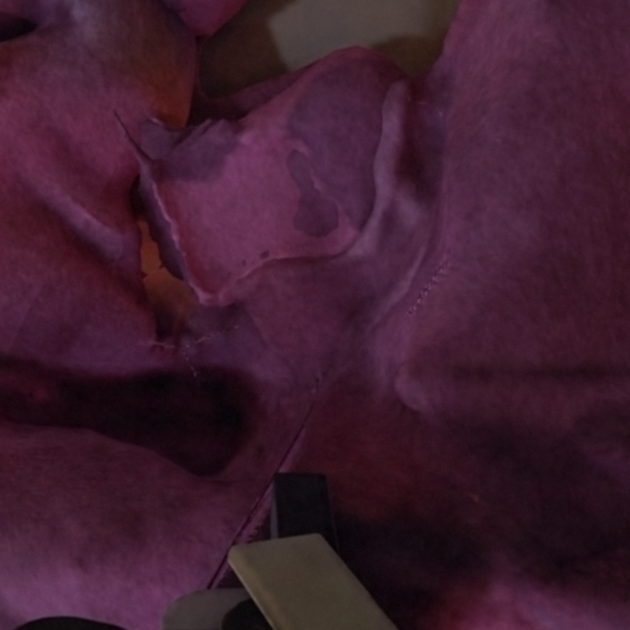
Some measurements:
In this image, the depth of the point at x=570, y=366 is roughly 6.6 inches.
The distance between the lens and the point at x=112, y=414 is 10.6 inches.
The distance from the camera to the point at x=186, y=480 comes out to 7.9 inches.
